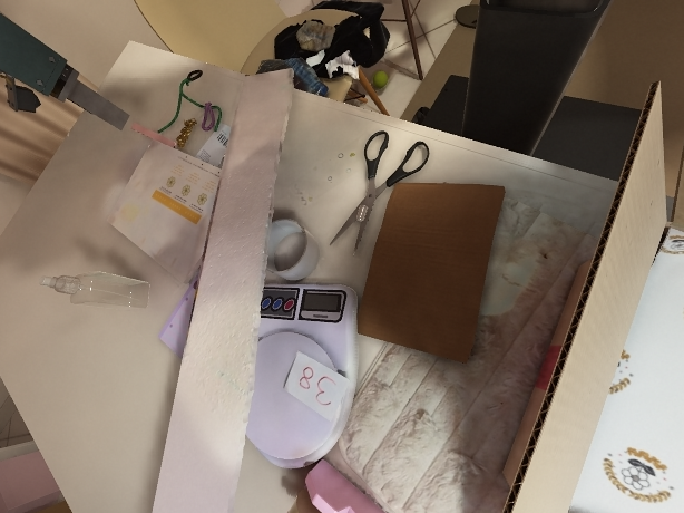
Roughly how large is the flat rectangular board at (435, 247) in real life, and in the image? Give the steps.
Actual size ≈ 21.9 cm
Edge pixels: (411, 348), (451, 183)
Size in pixels = √((451 - 411)² + (348 - 183)²) = 170 px
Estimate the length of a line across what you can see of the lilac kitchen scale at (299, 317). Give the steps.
Actual size ≈ 22.1 cm
Edge pixels: (294, 468), (315, 284)
Size in pixels = √((315 - 294)² + (468 - 284)²) = 185 px
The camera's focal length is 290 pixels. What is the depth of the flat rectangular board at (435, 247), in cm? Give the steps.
Distance = focal length · actual size / size in pixels = 290 · 21.9 / 170 = 37.4 cm
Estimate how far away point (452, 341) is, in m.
0.34
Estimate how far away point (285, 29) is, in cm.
101.9
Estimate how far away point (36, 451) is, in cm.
144.2
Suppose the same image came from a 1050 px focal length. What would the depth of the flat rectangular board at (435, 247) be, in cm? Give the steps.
Distance = focal length · actual size / size in pixels = 1050 · 21.9 / 170 = 135.3 cm
